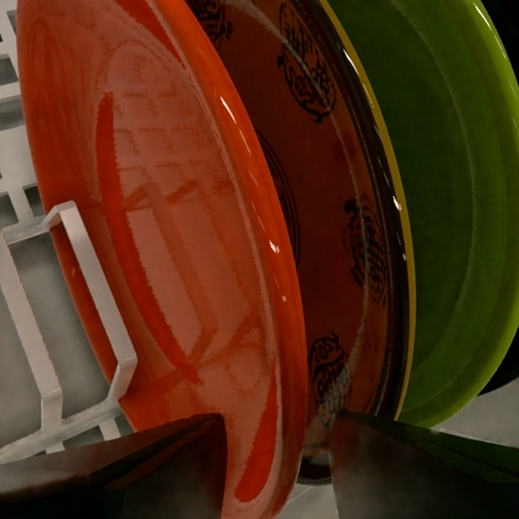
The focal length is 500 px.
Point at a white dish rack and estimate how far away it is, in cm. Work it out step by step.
Location: (21, 310)
Endpoints: (3, 294), (112, 294)
Size in pixels = 112 - 3 = 109 px
True size ≈ 3.2 cm
Distance = focal length · true size / size in pixels = 500 · 3.2 / 109 = 14.7 cm
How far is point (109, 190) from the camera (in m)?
0.17
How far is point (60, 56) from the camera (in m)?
0.15
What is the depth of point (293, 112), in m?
0.11
